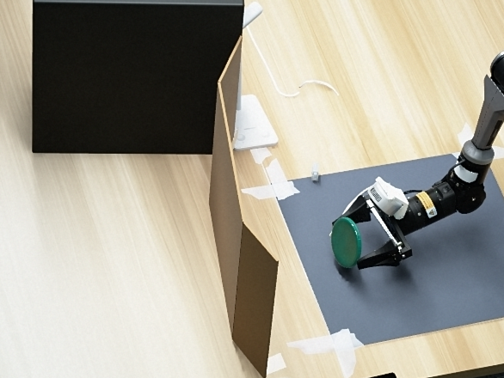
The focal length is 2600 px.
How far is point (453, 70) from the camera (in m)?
4.902
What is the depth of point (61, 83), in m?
4.535
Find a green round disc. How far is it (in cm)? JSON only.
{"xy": [346, 230], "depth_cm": 448.6}
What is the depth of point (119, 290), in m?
4.463
